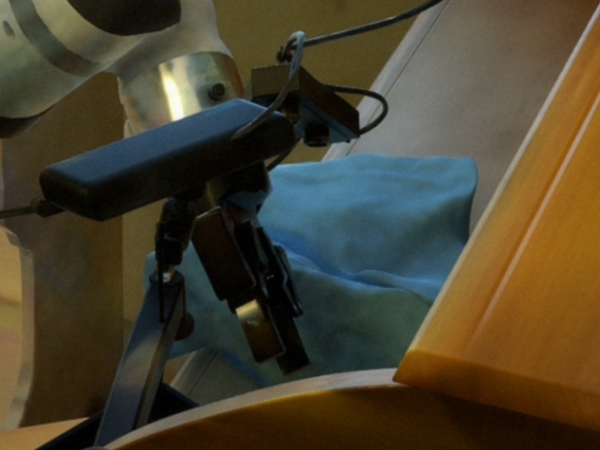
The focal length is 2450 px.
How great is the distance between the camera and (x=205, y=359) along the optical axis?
1.95m

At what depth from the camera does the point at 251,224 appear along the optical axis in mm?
1712

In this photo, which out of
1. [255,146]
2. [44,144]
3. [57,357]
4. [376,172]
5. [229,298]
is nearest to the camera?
[255,146]

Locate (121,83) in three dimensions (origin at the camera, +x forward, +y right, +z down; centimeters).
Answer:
(175.1, -12.8, -10.1)

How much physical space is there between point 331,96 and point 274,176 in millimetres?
266

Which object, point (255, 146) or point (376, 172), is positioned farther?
point (376, 172)

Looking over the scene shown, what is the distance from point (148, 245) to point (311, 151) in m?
0.28

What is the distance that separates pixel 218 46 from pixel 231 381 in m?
0.30

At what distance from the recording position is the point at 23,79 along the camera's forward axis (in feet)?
5.60

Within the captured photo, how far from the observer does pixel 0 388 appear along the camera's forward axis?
9.630 ft

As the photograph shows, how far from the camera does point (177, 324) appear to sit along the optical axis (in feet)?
5.23

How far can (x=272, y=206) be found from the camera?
1945 mm

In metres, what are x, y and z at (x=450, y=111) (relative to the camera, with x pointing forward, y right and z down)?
(2.277, 0.140, -0.106)

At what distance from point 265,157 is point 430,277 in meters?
0.35

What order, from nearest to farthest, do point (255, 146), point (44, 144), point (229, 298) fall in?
point (255, 146)
point (229, 298)
point (44, 144)

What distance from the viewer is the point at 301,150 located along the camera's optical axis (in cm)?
288.1

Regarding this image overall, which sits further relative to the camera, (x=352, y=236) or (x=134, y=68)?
(x=352, y=236)

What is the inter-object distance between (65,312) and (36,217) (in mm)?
196

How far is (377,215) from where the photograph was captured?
1.92 m

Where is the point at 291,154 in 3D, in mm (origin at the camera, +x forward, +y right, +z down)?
(2890, -10, -83)

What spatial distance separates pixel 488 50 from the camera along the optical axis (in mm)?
2373

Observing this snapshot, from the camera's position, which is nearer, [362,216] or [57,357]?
[362,216]

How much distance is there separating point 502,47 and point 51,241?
2.092 ft
